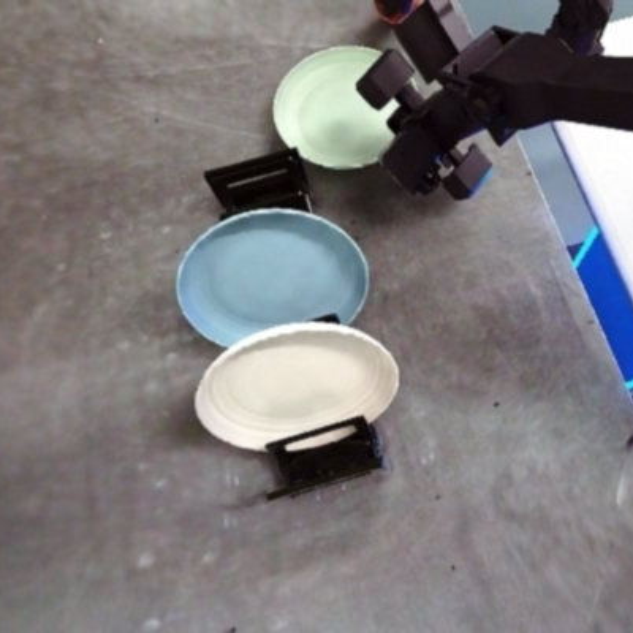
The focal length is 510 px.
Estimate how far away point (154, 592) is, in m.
0.550
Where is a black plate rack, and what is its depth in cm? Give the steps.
Pixel: (355, 461)
Edges: (278, 471), (379, 441)
Apparent size = √((379 - 278)² + (471 - 441)²) = 105 px
Actual size ≈ 11.4 cm
Distance from the camera = focal length · actual size / apparent size = 510 · 11.4 / 105 = 55.4 cm
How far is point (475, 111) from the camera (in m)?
0.449
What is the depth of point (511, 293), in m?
0.637
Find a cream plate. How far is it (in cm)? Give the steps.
Pixel: (266, 382)
Edges: (196, 408), (392, 357)
Apparent size = √((392 - 196)² + (408 - 357)²) = 203 px
Actual size ≈ 19.4 cm
Distance from the camera = focal length · actual size / apparent size = 510 · 19.4 / 203 = 48.7 cm
